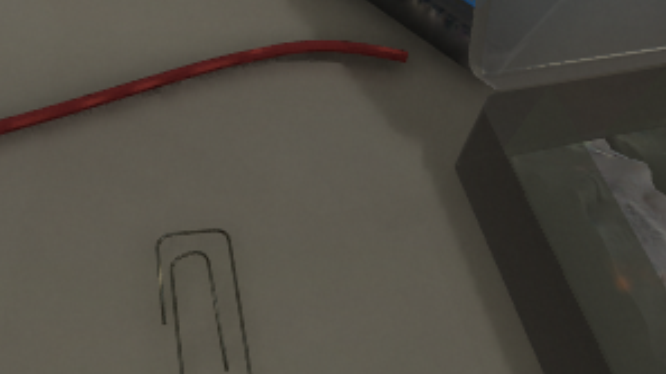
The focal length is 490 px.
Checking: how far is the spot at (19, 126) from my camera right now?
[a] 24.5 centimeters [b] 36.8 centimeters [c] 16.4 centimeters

[c]

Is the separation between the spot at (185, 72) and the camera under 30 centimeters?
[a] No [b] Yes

[b]

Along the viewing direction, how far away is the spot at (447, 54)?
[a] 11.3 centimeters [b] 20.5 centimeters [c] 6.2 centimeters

[b]

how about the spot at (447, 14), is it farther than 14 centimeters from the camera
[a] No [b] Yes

[b]

